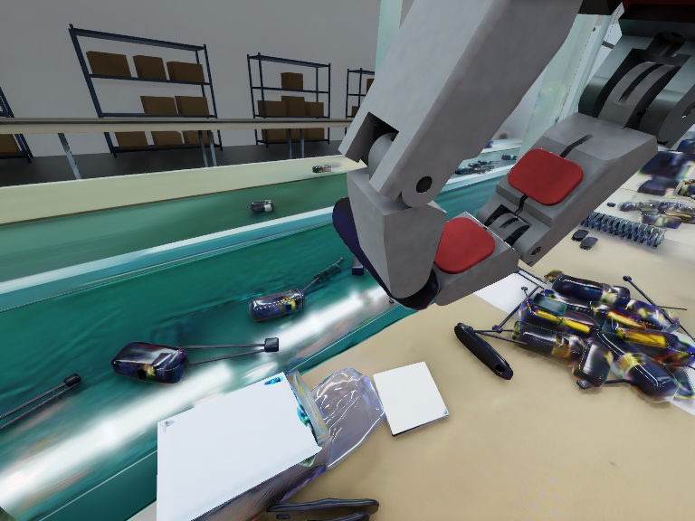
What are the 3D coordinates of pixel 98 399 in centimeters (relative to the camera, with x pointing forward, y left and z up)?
(35.9, 31.5, -17.6)

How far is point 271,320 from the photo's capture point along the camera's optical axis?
500mm

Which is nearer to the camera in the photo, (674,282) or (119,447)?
(119,447)

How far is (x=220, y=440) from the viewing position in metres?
0.253

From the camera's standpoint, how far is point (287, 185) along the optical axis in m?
1.269

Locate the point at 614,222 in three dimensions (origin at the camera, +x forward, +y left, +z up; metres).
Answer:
(0.900, -0.849, 0.119)

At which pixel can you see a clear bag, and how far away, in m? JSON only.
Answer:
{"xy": [336, 404], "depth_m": 0.316}

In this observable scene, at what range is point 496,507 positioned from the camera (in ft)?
0.890

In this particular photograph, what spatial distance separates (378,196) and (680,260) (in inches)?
43.33

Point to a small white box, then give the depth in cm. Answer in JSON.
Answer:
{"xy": [420, 393], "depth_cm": 36.8}

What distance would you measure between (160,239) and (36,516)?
0.613 metres

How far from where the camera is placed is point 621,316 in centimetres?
48.2

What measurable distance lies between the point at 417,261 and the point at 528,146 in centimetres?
63.6

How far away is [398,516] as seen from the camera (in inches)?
10.33

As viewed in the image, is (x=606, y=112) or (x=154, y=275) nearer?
(x=606, y=112)

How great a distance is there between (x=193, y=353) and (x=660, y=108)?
519 millimetres

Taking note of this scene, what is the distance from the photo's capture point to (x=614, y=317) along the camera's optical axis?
1.574 feet

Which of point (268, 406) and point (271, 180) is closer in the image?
point (268, 406)

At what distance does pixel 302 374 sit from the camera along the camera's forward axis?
398 millimetres
